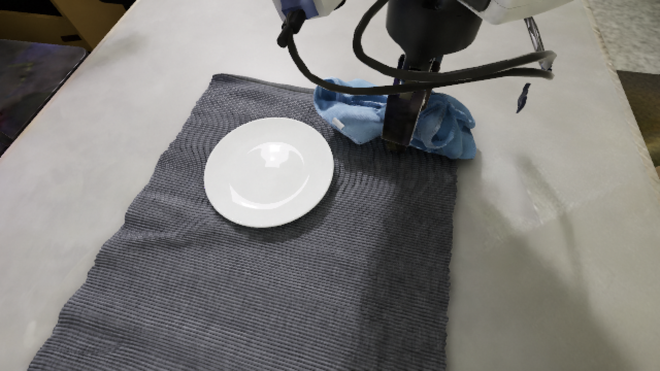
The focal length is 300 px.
the white plate - width: 139 mm
estimated depth of the white plate: 323 mm
